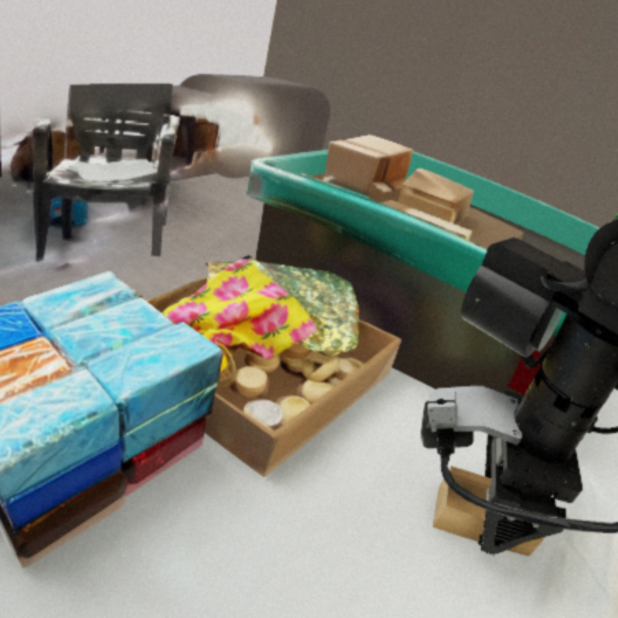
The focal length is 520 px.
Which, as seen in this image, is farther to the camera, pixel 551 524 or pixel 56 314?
pixel 56 314

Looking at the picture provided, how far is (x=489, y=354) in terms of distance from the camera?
54.1 centimetres

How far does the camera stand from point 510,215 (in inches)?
30.59

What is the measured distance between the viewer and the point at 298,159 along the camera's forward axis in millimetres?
628

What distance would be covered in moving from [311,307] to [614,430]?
349mm

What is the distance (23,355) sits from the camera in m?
0.328

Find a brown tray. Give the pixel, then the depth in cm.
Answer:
(243, 435), 42.3 cm

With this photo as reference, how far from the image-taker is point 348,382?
19.31 inches

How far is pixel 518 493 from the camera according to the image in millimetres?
336

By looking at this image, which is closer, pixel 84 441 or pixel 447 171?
pixel 84 441

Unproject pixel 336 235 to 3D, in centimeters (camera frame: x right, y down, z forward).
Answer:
(3.2, -8.4, 58.4)

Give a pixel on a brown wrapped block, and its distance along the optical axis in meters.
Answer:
(19, 543), 0.275 meters

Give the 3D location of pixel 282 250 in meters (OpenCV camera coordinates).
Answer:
(-0.032, -0.072, 0.631)

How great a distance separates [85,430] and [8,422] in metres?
0.050

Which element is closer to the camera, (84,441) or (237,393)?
(84,441)

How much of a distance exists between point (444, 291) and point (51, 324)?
0.390 meters

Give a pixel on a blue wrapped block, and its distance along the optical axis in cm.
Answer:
(29, 507), 27.8 cm

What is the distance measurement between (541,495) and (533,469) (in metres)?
0.022

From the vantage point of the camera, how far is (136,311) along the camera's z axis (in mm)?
409

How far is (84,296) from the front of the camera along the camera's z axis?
0.410 m
